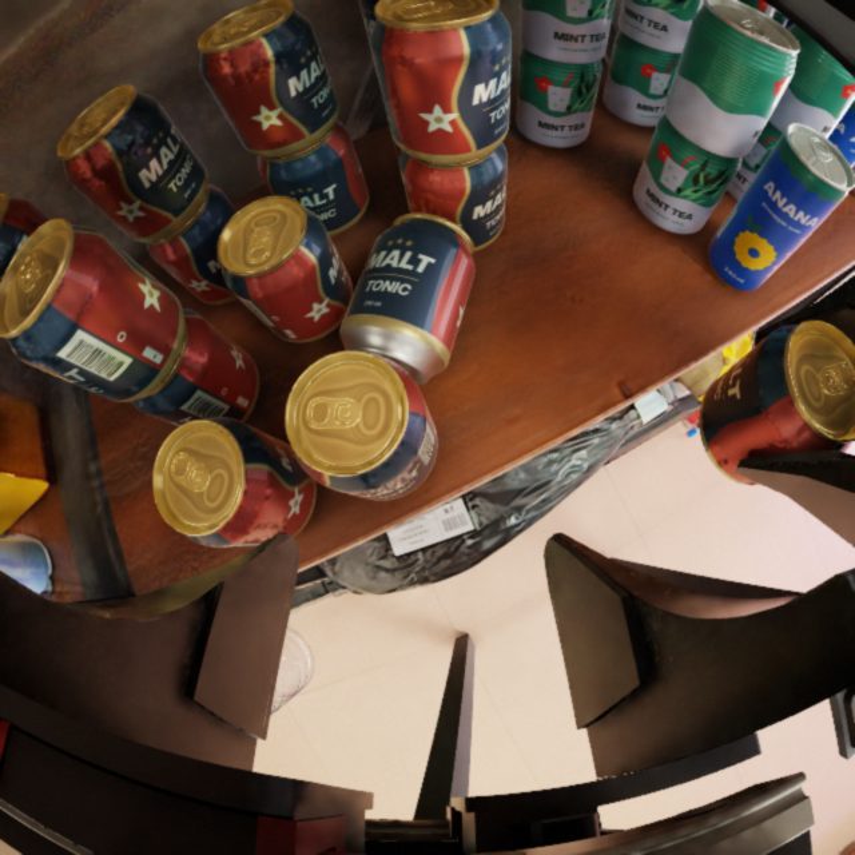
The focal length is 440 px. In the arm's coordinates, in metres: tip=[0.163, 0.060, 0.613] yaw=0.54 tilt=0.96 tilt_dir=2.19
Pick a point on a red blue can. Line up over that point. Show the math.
Red blue can: at (421, 317)
Going straight down, the gripper lands at: (464, 527)
Error right in the picture ~ -0.007 m
Error up in the picture ~ 0.107 m
Picture right, in the arm's axes = (cos(yaw), sin(yaw)) = (cos(0.54), sin(0.54)) = (0.858, 0.514)
Picture up, in the arm's axes = (-sin(yaw), cos(yaw)) = (-0.514, 0.858)
Move = error right * picture right + error up * picture up = -0.007 * (0.858, 0.514) + 0.107 * (-0.514, 0.858) = (-0.061, 0.088) m
Goal = tip + move = (0.163, 0.060) + (-0.061, 0.088) = (0.102, 0.148) m
Distance to move = sqrt((-0.061)**2 + 0.088**2) = 0.107 m
Lined up already (within 0.02 m)? 0.107 >= 0.02, so no
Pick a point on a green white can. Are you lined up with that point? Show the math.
Green white can: at (740, 74)
Going straight down, the gripper lands at: (464, 527)
Error right in the picture ~ 0.172 m
Error up in the picture ~ 0.212 m
Picture right, in the arm's axes = (cos(yaw), sin(yaw)) = (cos(0.54), sin(0.54)) = (0.858, 0.514)
Picture up, in the arm's axes = (-sin(yaw), cos(yaw)) = (-0.514, 0.858)
Move = error right * picture right + error up * picture up = 0.172 * (0.858, 0.514) + 0.212 * (-0.514, 0.858) = (0.039, 0.270) m
Goal = tip + move = (0.163, 0.060) + (0.039, 0.270) = (0.202, 0.330) m
Distance to move = sqrt(0.039**2 + 0.270**2) = 0.273 m
Lined up (within 0.02 m)? 0.273 >= 0.02, so no
